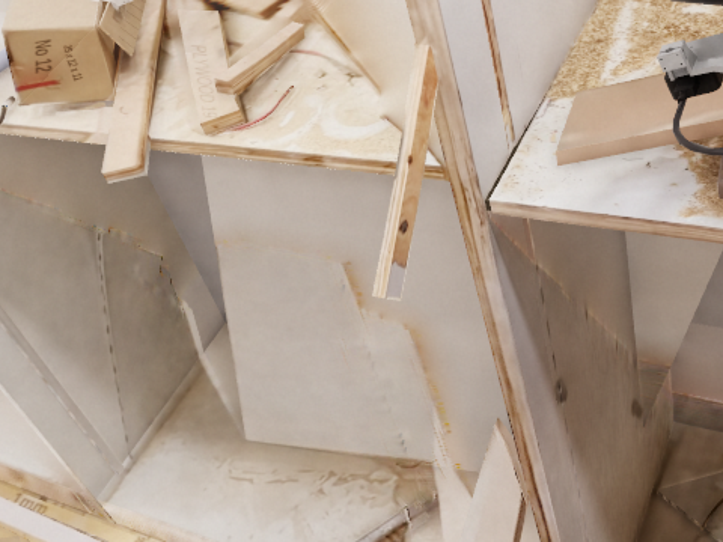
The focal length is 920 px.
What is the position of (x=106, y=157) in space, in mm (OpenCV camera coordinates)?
(-291, -130, 1069)

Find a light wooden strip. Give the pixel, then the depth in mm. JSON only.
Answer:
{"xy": [131, 118], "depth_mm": 1120}

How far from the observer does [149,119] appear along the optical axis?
112.5 centimetres

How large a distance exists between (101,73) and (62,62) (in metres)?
0.049

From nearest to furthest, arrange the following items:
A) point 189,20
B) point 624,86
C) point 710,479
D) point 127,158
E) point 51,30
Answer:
point 624,86, point 127,158, point 51,30, point 189,20, point 710,479

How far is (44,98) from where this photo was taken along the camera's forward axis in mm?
1196

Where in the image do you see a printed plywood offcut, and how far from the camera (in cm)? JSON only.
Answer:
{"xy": [219, 110], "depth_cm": 107.5}

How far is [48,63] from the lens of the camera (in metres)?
1.161

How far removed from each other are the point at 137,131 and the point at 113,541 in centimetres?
151.9

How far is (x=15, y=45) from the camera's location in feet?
3.729

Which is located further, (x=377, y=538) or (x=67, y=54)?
(x=377, y=538)

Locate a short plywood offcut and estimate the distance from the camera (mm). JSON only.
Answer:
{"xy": [277, 42], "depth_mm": 1144}

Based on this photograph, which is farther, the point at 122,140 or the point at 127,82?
the point at 127,82

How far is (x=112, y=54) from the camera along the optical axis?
47.44 inches

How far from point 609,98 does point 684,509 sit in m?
1.192

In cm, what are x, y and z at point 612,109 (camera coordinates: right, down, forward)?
(25.6, -16.5, 93.5)

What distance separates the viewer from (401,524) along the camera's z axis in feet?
6.558

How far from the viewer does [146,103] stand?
113.7 centimetres

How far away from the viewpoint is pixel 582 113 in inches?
37.10

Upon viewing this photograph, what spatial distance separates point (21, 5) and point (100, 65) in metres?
0.121
